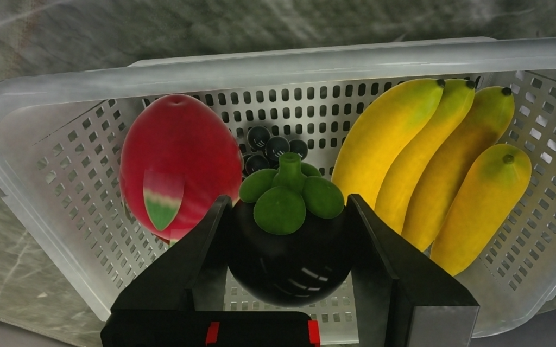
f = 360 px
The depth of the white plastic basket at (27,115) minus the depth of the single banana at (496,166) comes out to -1.3 in.
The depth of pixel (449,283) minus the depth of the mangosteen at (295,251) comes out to -1.0 in.
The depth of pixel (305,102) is 10.8 in.
